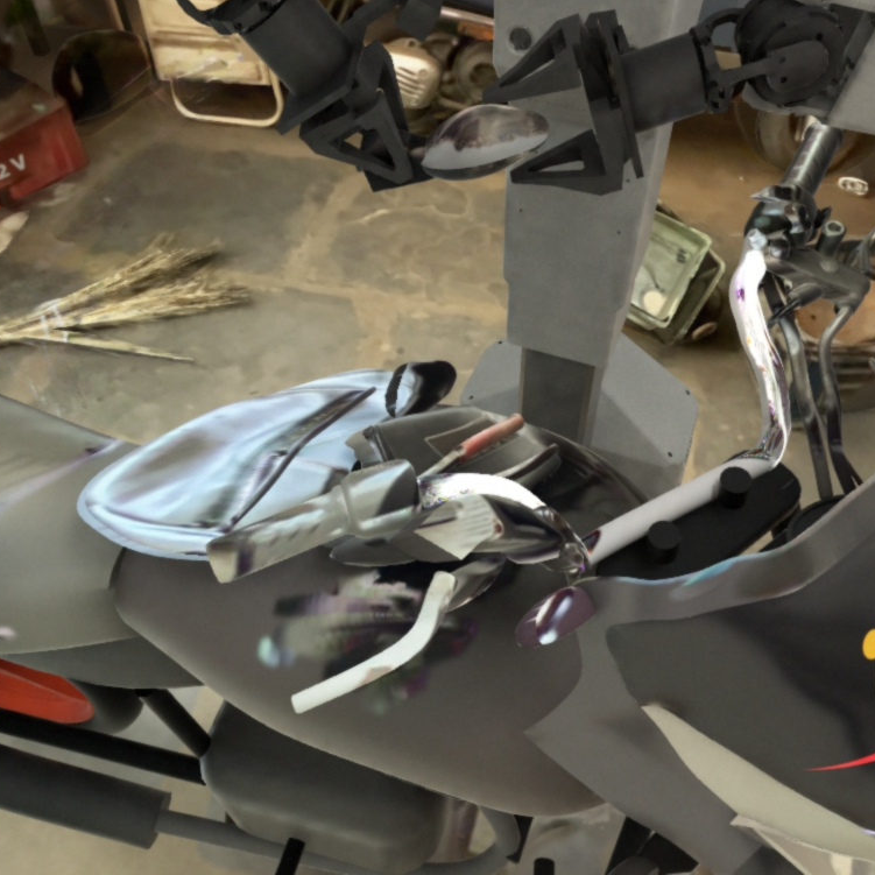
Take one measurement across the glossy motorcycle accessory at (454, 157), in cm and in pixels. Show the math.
Physical size ≈ 4.9 cm
Edge pixels: (444, 121), (462, 180)
Size in the image = √((462 - 444)² + (180 - 121)²) = 62 px
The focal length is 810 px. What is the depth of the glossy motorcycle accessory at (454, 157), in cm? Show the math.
Depth = focal length × physical size / size in the image = 810 × 4.9 / 62 = 64.0 cm
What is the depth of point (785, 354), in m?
2.066
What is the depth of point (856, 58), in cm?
60.2
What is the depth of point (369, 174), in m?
0.643
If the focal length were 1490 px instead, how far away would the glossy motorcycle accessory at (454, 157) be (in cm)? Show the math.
Depth = focal length × physical size / size in the image = 1490 × 4.9 / 62 = 117.8 cm
